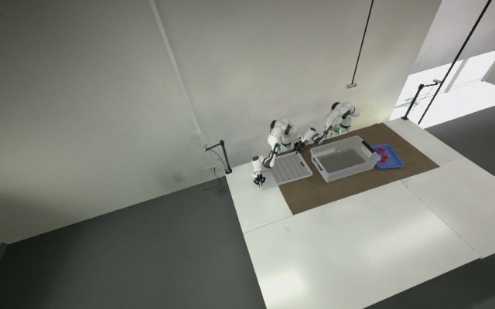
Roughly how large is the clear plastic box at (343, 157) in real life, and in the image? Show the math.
True size: about 61.8 cm
Edges: (315, 166), (373, 149)
Apparent size = sqrt((373 - 315)^2 + (166 - 149)^2) = 60 px
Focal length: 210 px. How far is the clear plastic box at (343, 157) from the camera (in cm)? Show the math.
Distance = focal length * true size / apparent size = 210 * 61.8 / 60 = 216.3 cm
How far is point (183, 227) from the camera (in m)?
2.800
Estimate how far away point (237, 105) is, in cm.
254.8
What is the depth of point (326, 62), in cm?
251.0
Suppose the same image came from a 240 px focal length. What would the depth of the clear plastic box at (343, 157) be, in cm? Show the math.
Distance = focal length * true size / apparent size = 240 * 61.8 / 60 = 247.2 cm
